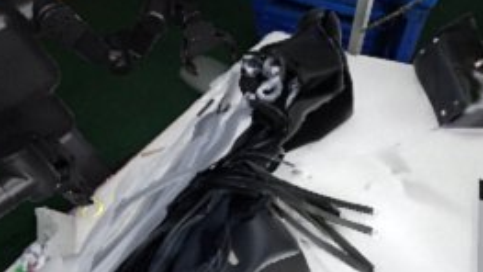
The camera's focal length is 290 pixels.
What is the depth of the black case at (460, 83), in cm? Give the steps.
Actual span ≈ 30.9 cm
Edge pixels: (437, 31), (481, 128)
Span in the image = sqrt((481 - 437)^2 + (128 - 31)^2) = 107 px
Distance = focal length * actual span / span in the image = 290 * 30.9 / 107 = 83.7 cm
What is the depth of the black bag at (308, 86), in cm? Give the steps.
Actual span ≈ 33.3 cm
Edge pixels: (277, 40), (338, 130)
Span in the image = sqrt((338 - 277)^2 + (130 - 40)^2) = 109 px
Distance = focal length * actual span / span in the image = 290 * 33.3 / 109 = 88.6 cm
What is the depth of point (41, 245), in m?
0.735
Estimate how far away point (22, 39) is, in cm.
66.1
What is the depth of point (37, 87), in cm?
73.6
